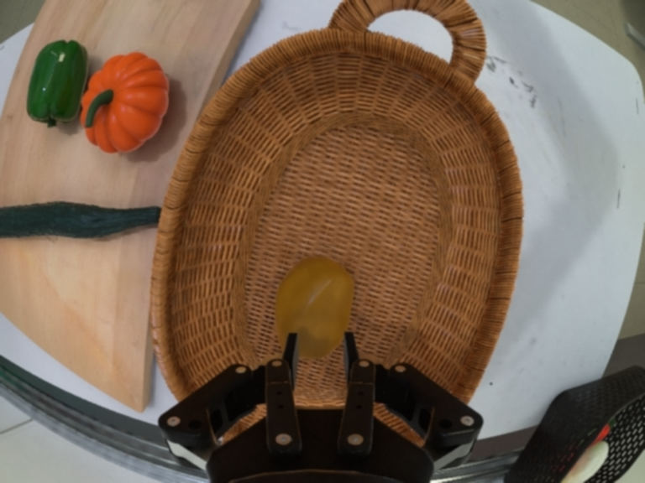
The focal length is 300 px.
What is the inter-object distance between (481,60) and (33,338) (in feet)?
1.974

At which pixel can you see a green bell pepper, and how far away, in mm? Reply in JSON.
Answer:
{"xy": [52, 89], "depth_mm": 164}

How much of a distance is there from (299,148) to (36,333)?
0.444 m

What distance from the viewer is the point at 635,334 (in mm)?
919

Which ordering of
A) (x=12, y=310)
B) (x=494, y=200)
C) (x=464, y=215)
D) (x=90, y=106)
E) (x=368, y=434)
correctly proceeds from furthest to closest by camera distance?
(x=12, y=310)
(x=464, y=215)
(x=494, y=200)
(x=90, y=106)
(x=368, y=434)

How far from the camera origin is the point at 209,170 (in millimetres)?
204

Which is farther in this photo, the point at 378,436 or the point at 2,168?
the point at 2,168

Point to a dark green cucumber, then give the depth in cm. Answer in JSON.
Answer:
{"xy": [30, 223], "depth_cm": 20.3}

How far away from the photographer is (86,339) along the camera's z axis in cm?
26.4

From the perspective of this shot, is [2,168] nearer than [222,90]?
No

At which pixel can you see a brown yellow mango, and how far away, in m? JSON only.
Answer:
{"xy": [302, 303], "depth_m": 0.207}

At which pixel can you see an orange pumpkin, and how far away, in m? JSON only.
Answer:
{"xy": [130, 96], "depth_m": 0.168}

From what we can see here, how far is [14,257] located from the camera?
247mm

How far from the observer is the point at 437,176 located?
0.808 feet

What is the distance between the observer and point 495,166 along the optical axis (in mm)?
194

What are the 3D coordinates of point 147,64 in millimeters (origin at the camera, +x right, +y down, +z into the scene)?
(-135, -136, 171)

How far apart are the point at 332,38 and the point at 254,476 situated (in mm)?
208

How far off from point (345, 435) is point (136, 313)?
260 mm

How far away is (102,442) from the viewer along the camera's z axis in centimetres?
35.4

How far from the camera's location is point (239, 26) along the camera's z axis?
21.3cm

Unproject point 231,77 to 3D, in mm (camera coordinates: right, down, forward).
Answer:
(-56, -100, 155)
